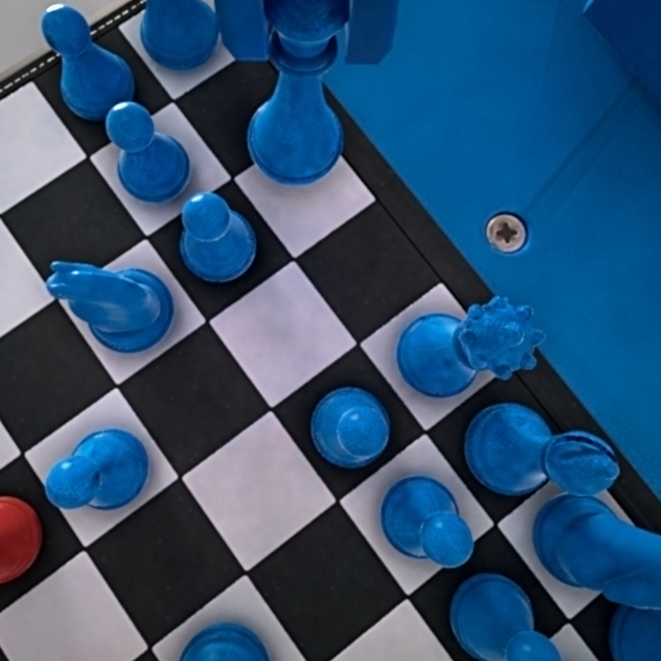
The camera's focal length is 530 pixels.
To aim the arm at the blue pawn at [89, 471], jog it 2.3 cm to the left and 5.9 cm down.
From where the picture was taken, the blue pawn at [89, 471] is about 8.2 cm away.
